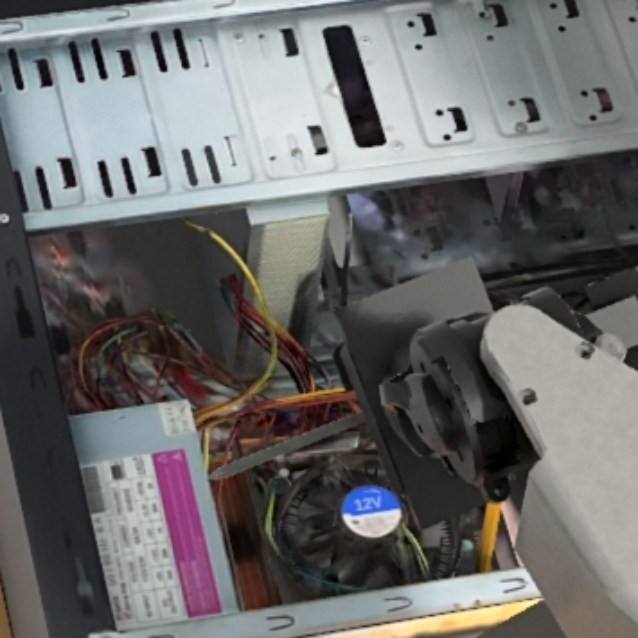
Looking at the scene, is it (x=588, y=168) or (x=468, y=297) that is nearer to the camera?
(x=468, y=297)

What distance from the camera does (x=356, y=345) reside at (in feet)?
4.785

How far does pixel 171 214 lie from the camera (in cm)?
168.4

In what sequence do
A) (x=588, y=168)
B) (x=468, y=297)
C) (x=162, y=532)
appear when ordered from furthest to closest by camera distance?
(x=588, y=168)
(x=162, y=532)
(x=468, y=297)

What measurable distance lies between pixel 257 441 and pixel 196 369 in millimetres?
49

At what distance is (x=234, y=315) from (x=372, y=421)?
26.8 cm

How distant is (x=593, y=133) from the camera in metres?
1.741

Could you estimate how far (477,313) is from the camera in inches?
55.19

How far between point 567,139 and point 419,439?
384 millimetres

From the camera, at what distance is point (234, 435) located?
172.6 centimetres

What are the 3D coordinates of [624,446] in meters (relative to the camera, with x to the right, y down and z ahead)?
(0.116, 0.048, 1.287)

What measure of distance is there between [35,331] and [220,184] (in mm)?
137

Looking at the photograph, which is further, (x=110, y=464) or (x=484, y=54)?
(x=484, y=54)

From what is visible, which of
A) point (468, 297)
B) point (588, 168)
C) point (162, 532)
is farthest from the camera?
point (588, 168)

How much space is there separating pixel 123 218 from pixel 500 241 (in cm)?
24.6

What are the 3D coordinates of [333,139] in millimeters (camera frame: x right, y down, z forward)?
(7, -91, 1725)

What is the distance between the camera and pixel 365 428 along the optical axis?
70.17 inches

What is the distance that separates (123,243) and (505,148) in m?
0.242

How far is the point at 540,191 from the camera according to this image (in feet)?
6.065

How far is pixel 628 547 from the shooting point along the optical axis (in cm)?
127.0

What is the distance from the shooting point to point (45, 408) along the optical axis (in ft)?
5.251

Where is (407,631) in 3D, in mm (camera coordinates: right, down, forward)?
(41, 144, 1561)

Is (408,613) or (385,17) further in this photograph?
(385,17)
